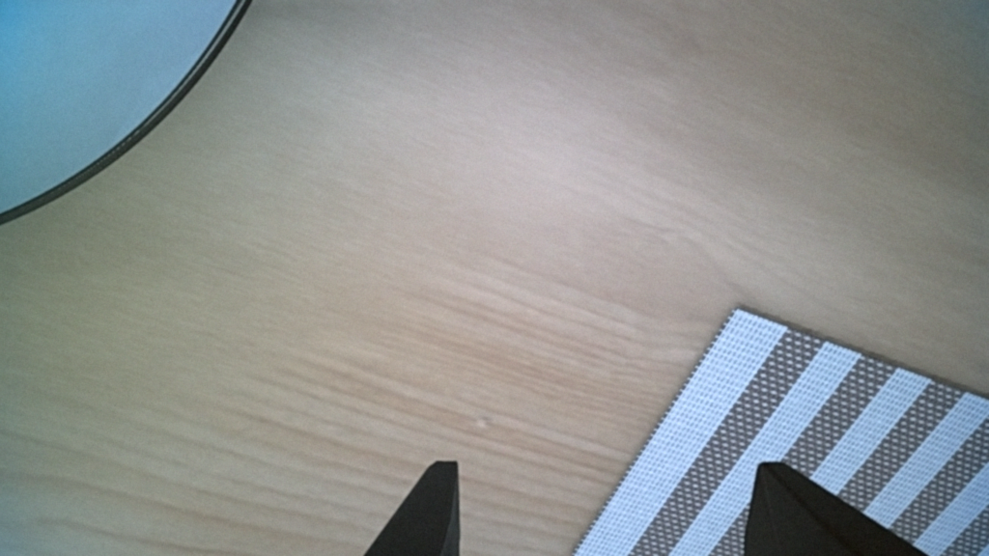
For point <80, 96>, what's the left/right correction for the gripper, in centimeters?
Left 7.8 centimeters
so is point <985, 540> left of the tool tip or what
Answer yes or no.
No
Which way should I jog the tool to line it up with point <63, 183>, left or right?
Left
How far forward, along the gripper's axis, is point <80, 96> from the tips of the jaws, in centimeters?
5.3 centimeters
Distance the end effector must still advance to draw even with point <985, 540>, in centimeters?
10.8 centimeters
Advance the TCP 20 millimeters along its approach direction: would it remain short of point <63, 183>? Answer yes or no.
Yes
